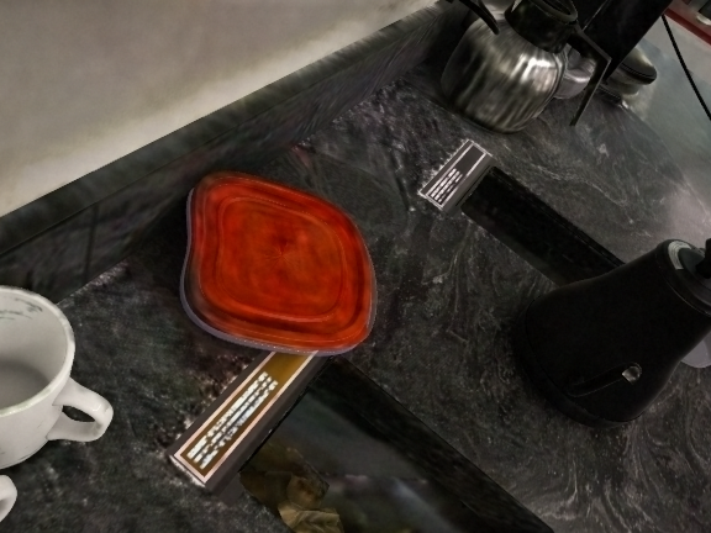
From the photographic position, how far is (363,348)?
520 millimetres

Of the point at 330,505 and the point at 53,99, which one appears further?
the point at 330,505

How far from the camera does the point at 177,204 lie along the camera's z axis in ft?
1.587

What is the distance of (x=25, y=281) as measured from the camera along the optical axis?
0.361 meters

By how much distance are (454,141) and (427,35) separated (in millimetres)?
165

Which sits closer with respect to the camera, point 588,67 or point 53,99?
point 53,99

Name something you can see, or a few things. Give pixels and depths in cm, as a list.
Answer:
- black kettle lid [684,269]: 50.4 cm
- steel carafe [490,80]: 82.3 cm
- red lidded container [248,342]: 42.0 cm

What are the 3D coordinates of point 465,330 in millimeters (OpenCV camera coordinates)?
(112, 65, 593)

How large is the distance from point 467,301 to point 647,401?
0.626ft

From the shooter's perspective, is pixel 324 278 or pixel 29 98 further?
pixel 324 278

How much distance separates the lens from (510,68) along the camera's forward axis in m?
0.807

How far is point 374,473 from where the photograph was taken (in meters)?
0.618

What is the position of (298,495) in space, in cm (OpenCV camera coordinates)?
(-6.1, 24.2, 60.5)

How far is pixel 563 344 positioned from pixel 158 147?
1.328ft

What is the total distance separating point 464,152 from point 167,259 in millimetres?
476

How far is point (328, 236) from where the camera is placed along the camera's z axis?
51.9cm

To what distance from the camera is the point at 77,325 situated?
16.35 inches

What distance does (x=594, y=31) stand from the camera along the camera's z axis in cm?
114.4
